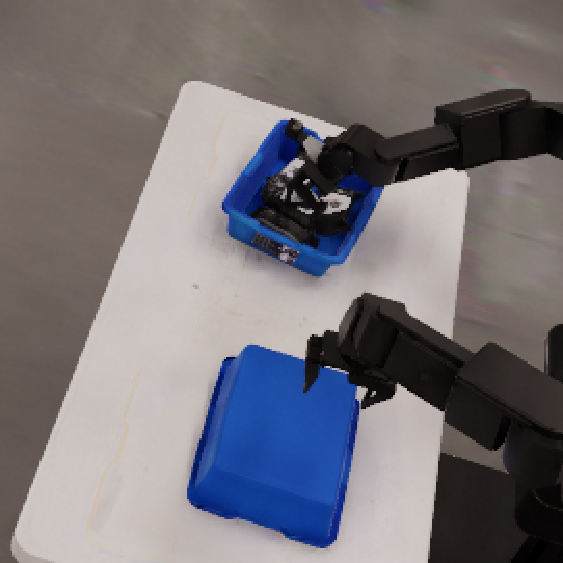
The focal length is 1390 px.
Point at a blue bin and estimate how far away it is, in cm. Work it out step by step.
Pixel: (256, 412)
Opposite edges: (204, 421), (350, 465)
Size in the image = sqrt((350 - 204)^2 + (465 - 421)^2) = 152 px
Real size: about 24.1 cm
Depth = focal length * real size / size in the image = 1390 * 24.1 / 152 = 220.4 cm
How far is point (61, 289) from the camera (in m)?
3.39
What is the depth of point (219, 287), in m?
2.42
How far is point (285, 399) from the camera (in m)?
2.17
